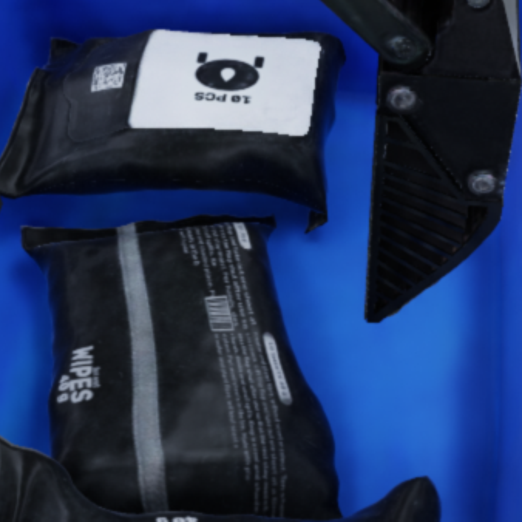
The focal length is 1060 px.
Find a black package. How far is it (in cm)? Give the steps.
Location: (173, 121)
Opposite edges: (23, 98), (328, 134)
Apparent size = sqrt((328 - 23)^2 + (134 - 98)^2) = 307 px
Actual size: about 11.1 cm
Distance from the camera = focal length * actual size / apparent size = 1060 * 11.1 / 307 = 38.3 cm
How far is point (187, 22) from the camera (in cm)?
41.6
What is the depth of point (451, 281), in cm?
37.2
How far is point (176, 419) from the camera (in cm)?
29.9
